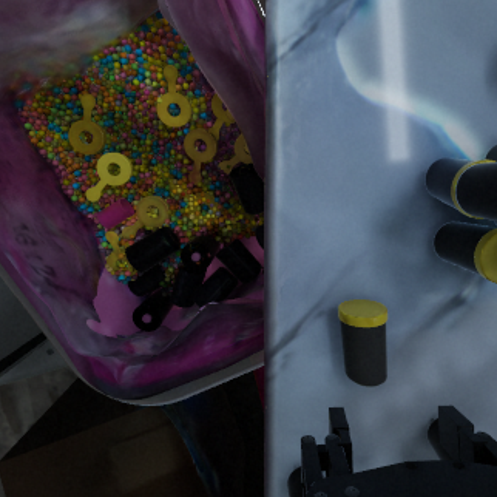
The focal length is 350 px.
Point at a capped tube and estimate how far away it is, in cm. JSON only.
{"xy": [358, 331], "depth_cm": 21.6}
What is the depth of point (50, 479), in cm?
67.8
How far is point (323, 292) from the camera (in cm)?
24.1
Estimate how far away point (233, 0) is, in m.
0.232
